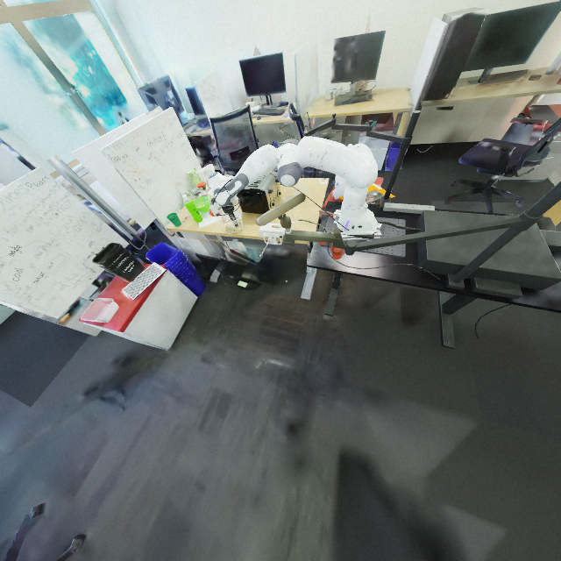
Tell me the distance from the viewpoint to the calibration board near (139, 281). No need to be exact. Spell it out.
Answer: fifty-six inches
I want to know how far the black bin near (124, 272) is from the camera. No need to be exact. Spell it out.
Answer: fifty-four inches
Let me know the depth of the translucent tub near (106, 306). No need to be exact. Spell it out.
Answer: fifty-two inches
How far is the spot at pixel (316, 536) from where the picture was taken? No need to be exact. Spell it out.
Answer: thirty-eight inches
